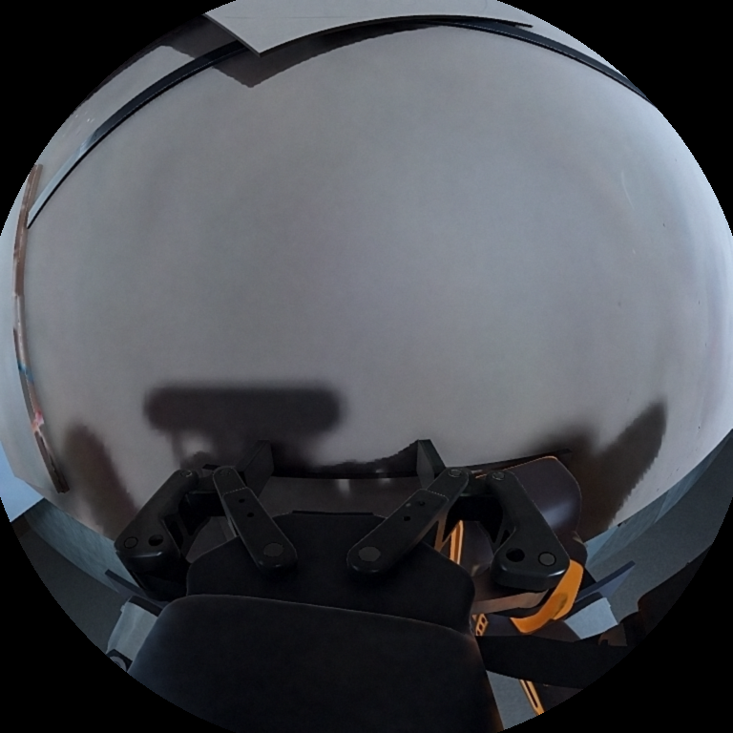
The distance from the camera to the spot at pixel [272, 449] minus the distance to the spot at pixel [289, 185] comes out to 26 millimetres.
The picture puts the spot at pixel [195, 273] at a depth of 128 millimetres.
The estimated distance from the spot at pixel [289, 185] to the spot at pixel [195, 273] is 74 millimetres.
